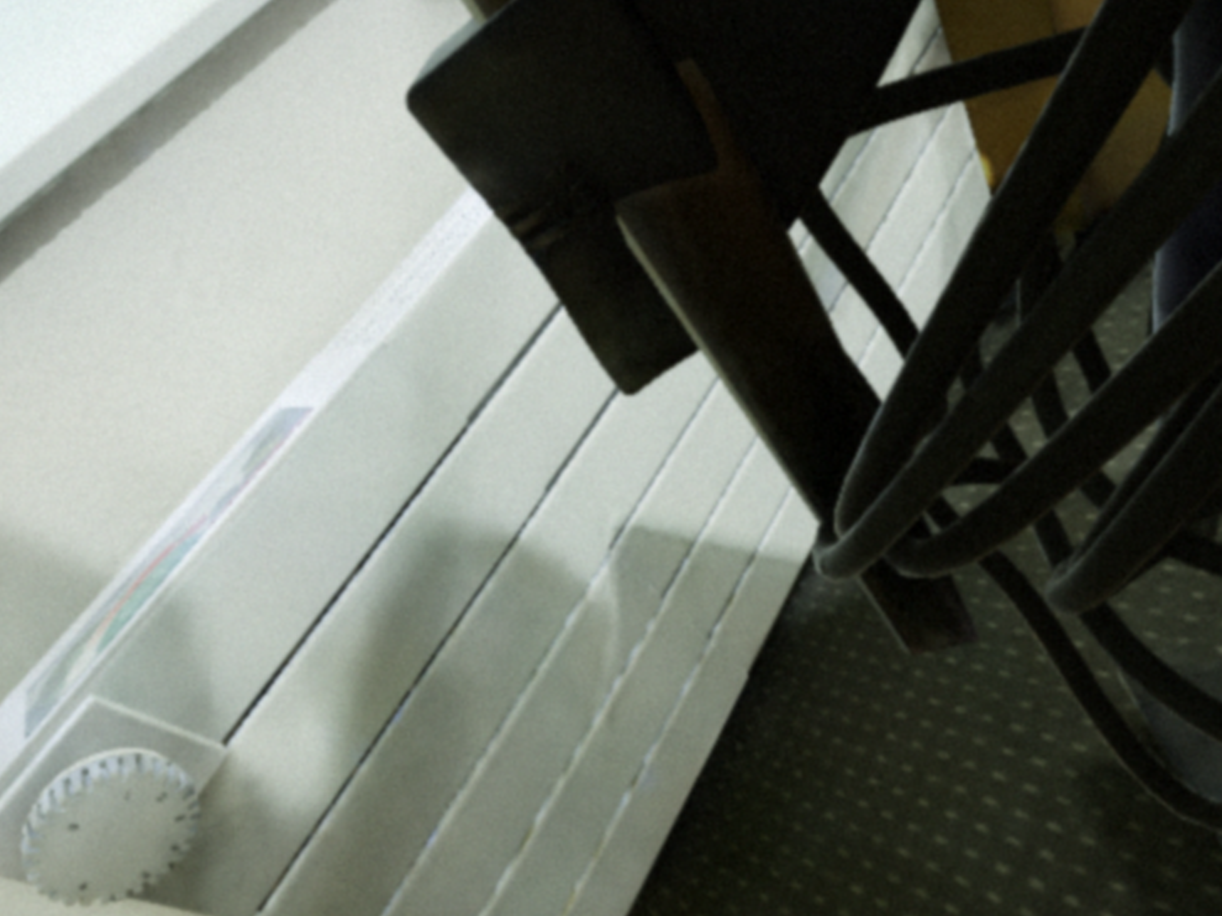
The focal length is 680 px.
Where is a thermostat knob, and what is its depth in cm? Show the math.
Location: (129, 830)
Edge pixels: (83, 768), (136, 893)
Apparent size = √((136 − 83)² + (893 − 768)²) = 136 px
True size ≈ 6.0 cm
Depth = focal length × true size / apparent size = 680 × 6.0 / 136 = 30.0 cm
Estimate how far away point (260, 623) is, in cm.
35.8
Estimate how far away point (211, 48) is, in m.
0.401
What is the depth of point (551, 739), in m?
0.497
